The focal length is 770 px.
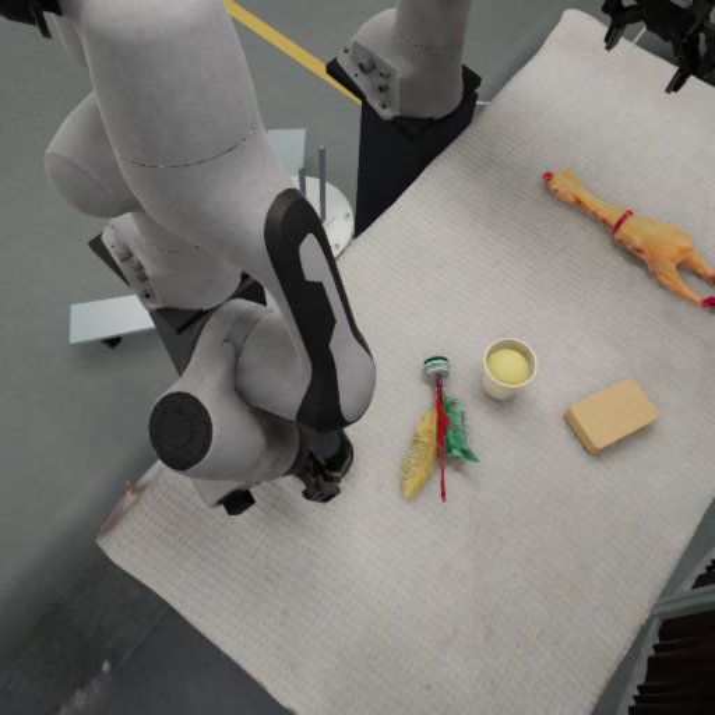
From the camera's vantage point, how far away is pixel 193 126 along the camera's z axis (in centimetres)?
51.2

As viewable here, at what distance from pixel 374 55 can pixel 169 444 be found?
798 mm

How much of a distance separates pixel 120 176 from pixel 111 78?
296mm

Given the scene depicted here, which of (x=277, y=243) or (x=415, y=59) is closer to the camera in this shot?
(x=277, y=243)

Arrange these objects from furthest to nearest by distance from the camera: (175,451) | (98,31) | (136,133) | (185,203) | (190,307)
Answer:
(190,307) → (175,451) → (185,203) → (136,133) → (98,31)

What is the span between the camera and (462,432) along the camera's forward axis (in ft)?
3.418

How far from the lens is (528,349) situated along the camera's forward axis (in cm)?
104.3

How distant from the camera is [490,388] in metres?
1.068

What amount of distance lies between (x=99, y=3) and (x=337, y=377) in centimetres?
34.2

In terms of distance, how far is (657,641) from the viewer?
150.4 cm

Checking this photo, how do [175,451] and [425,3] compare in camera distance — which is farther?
[425,3]

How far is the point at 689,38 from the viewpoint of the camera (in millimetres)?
889

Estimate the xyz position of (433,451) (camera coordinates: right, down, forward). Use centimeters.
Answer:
(10.3, 12.8, 104.7)

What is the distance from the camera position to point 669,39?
88.4cm

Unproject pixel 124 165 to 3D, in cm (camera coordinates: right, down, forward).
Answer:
(-16.6, -13.7, 54.9)

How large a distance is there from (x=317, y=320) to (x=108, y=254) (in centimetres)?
62.4

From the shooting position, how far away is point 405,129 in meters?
1.257

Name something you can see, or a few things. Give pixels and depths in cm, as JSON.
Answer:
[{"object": "tan rectangular block", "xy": [605, 407], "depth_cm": 106.0}, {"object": "feather shuttlecock", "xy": [436, 369], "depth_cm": 106.8}, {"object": "orange rubber chicken", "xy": [668, 252], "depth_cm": 113.9}, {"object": "white paper cup", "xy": [514, 345], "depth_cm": 105.6}]
